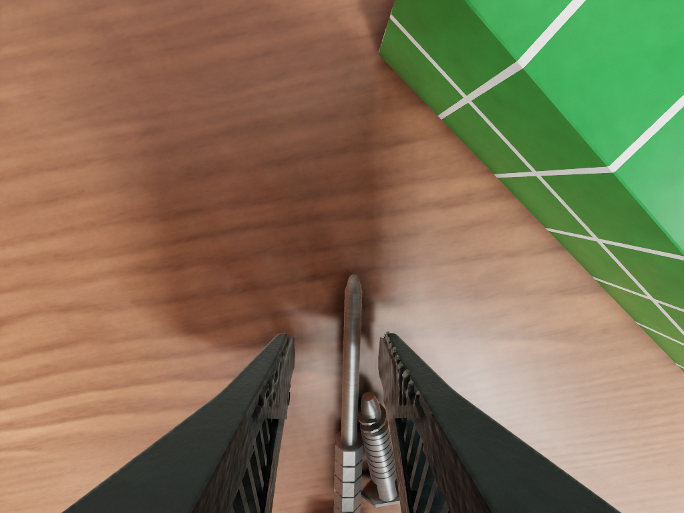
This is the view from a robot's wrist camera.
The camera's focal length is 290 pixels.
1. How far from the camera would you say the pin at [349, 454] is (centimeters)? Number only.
10.8
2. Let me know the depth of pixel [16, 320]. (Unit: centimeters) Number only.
10.5
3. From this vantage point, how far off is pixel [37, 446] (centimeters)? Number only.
11.8
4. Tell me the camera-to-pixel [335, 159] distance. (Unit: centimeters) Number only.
9.4
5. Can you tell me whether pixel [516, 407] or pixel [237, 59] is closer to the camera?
pixel [237, 59]
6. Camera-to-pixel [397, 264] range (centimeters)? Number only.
10.2
